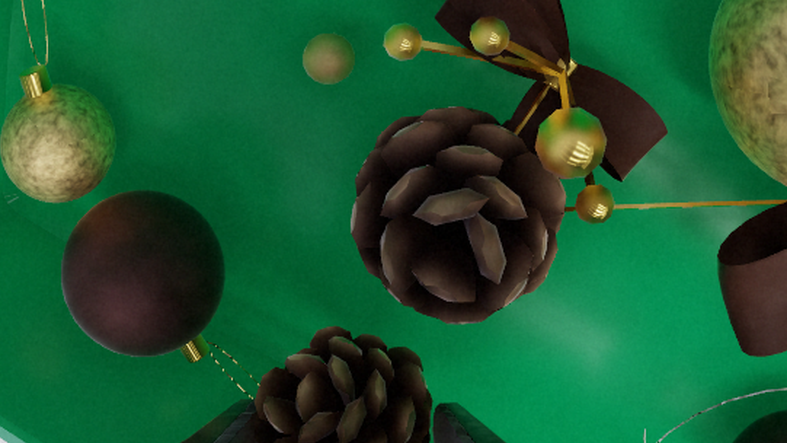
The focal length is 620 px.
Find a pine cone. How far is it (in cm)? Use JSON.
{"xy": [341, 383], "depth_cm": 12.0}
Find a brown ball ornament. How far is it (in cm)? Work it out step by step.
Location: (169, 290)
Edges: (147, 356), (197, 210)
Apparent size = sqrt((197 - 147)^2 + (356 - 210)^2) = 154 px
Physical size: about 3.5 cm
Depth = focal length * physical size / apparent size = 620 * 3.5 / 154 = 14.1 cm
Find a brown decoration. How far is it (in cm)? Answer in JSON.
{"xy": [457, 248], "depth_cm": 9.9}
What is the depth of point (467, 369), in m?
0.16
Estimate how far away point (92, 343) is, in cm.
16.0
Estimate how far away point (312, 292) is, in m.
0.16
